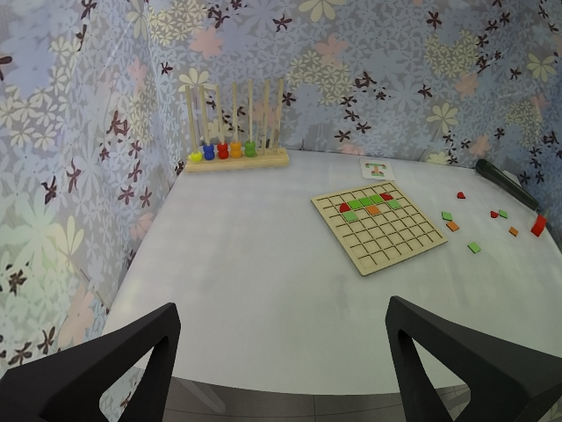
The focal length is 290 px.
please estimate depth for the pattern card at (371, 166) 73.1 cm.
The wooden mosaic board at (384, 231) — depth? 54.7 cm.
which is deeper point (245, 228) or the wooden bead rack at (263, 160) The wooden bead rack at (263, 160).
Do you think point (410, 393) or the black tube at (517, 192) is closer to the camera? Point (410, 393).
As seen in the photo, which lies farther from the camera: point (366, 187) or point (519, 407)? Point (366, 187).
